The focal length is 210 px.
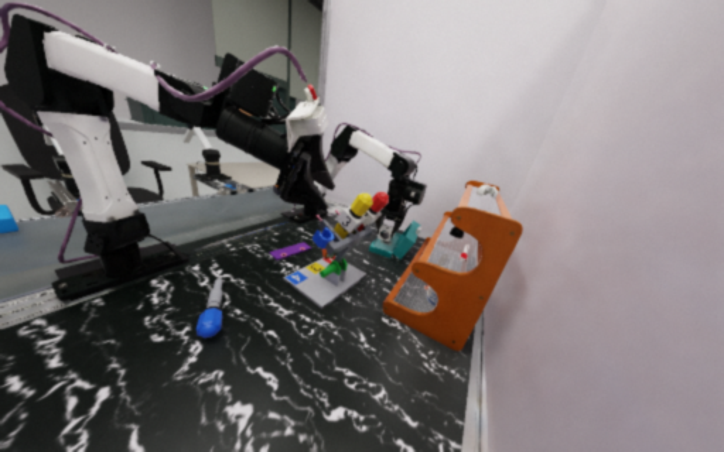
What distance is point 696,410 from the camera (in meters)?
0.112

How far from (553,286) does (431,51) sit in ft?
3.216

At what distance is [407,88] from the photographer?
941mm

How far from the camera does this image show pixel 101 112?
38.9cm

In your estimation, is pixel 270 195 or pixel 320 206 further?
pixel 270 195

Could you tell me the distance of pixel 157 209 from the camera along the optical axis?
0.832 meters

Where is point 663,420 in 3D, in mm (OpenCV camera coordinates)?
(178, 115, 124)

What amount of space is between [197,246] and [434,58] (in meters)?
1.125

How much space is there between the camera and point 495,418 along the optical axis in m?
0.338

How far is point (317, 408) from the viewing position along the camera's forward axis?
32.6 cm

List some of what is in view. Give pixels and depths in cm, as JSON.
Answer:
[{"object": "blue-headed rod", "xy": [211, 321], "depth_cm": 38.9}]

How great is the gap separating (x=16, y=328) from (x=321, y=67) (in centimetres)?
129.4

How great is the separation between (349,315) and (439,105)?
89.9 cm

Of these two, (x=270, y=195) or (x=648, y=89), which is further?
(x=270, y=195)

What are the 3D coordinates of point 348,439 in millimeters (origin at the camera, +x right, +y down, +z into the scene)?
(-19, 304, 299)

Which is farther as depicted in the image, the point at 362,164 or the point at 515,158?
the point at 362,164

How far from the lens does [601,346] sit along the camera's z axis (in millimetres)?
184

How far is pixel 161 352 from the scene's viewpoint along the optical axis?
0.364 m
